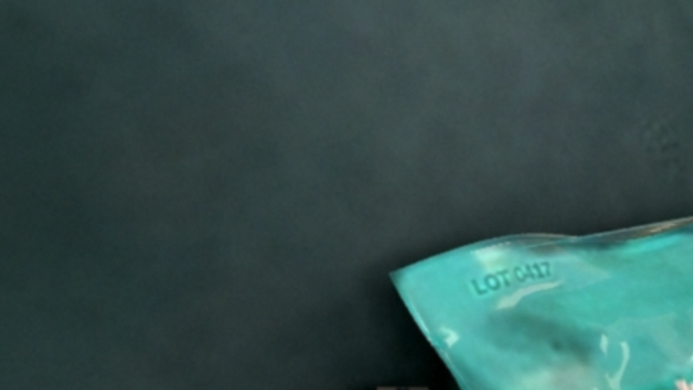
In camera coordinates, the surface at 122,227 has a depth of 5.3 inches.
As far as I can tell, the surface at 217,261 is 5.6 inches from the camera.
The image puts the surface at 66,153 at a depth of 5.2 inches.
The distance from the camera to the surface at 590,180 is 7.1 inches.
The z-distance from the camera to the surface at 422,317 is 5.4 inches.
